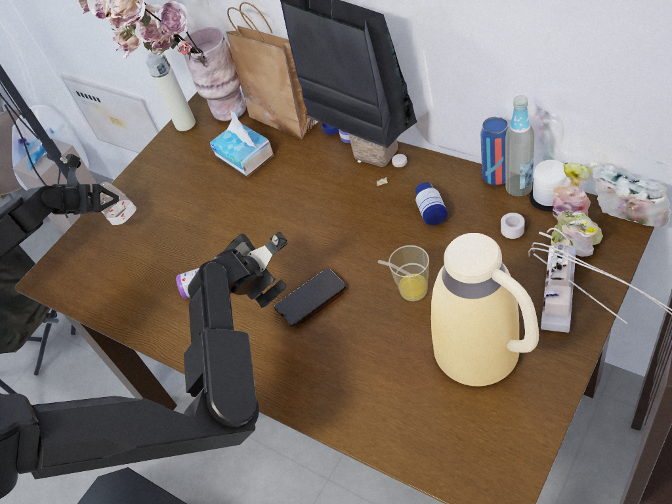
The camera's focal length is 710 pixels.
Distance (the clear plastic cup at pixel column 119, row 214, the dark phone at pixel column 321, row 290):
56 cm
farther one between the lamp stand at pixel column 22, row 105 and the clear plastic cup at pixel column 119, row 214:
the lamp stand
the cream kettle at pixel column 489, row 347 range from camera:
128 cm
